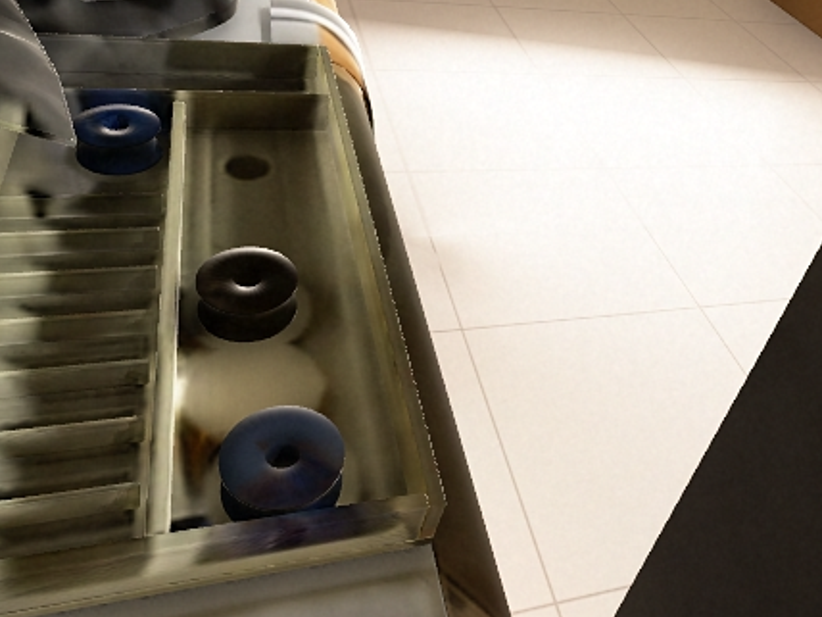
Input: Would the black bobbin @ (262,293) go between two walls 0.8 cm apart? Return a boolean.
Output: false
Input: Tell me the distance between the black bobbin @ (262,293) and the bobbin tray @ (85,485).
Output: 4.8 cm
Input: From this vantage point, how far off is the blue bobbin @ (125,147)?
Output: 19.2 cm
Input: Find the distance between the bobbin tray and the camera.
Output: 12.9 cm
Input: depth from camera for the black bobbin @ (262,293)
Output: 16.0 cm
